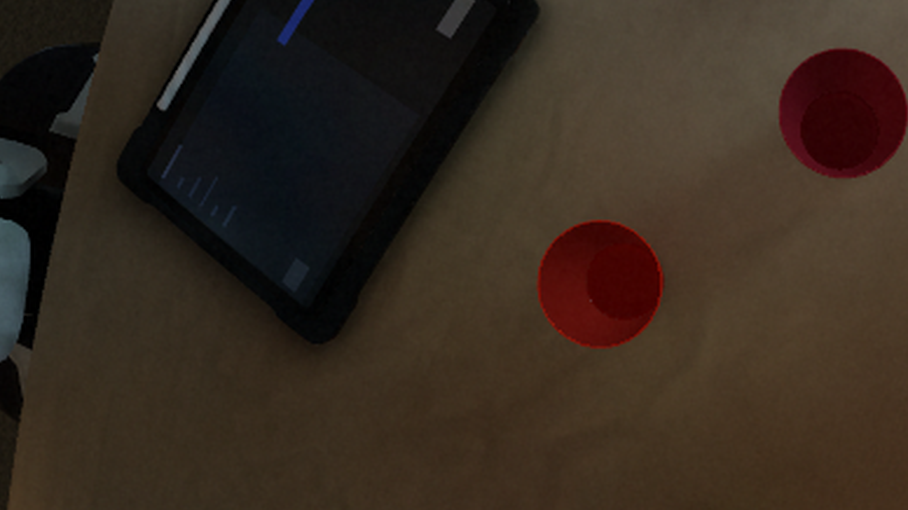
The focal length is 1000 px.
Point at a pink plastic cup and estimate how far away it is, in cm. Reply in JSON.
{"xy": [845, 115], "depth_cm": 65.4}
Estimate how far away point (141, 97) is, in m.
0.82
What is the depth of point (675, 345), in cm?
67.9
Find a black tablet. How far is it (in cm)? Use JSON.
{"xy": [286, 134], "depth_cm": 76.1}
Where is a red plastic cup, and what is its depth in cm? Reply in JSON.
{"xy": [593, 302], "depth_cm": 69.6}
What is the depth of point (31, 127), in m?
1.34
